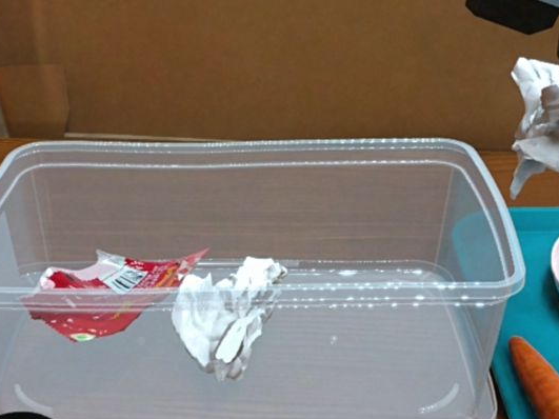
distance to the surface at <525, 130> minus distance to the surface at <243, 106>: -13.0 inches
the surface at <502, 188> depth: 34.4 inches
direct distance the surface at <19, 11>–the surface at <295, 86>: 10.3 inches
